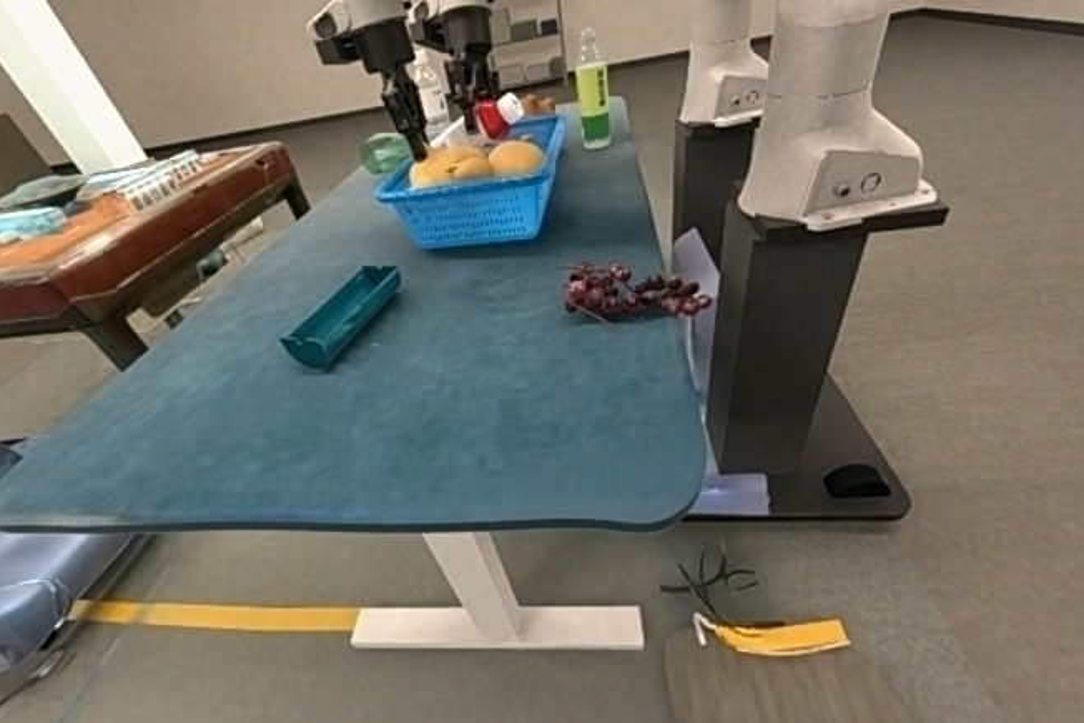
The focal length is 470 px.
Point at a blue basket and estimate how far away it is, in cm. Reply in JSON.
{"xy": [458, 230], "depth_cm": 71.2}
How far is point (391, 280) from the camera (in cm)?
62.4
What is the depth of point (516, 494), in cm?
36.8
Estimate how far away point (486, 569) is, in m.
0.762
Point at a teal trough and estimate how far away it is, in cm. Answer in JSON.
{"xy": [321, 346], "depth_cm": 51.6}
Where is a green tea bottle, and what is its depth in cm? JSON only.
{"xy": [591, 93], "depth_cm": 95.8}
